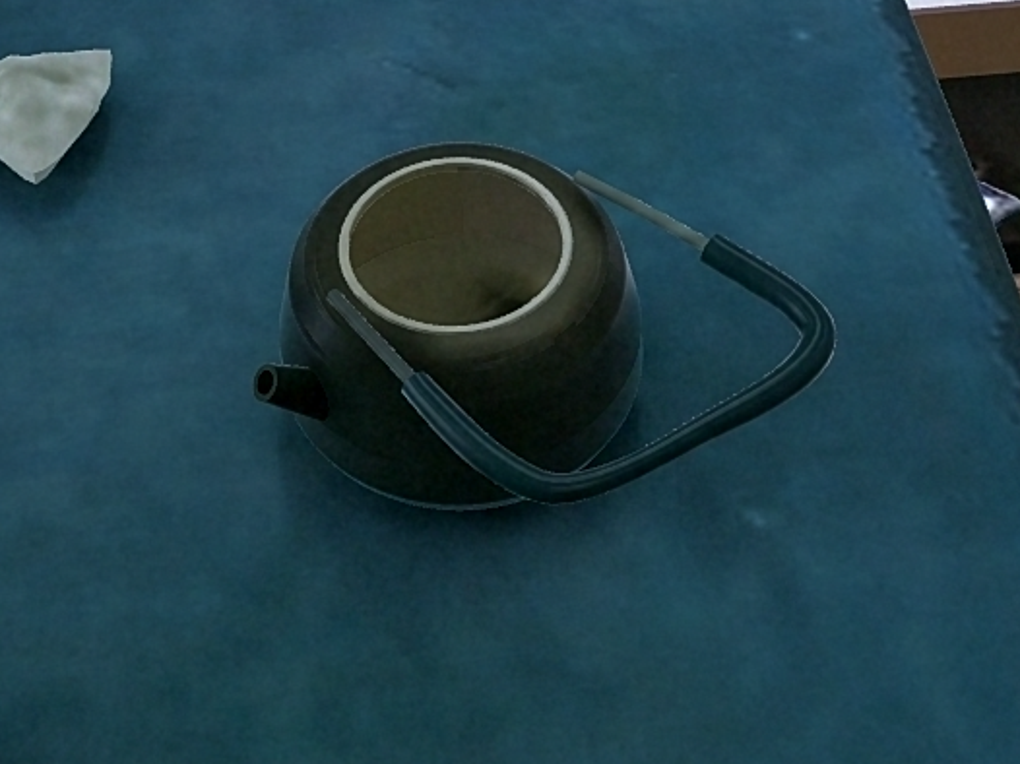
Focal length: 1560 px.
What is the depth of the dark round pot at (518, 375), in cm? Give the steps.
Physical size ≈ 11.5 cm
Opposite edges: (289, 269), (749, 422)
Size in pixels = √((749 − 289)² + (422 − 269)²) = 485 px
Distance from the camera = focal length × physical size ÷ size in pixels = 1560 × 11.5 ÷ 485 = 37.0 cm
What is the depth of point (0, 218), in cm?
45.5
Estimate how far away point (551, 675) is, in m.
0.36
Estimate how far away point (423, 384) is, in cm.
33.9
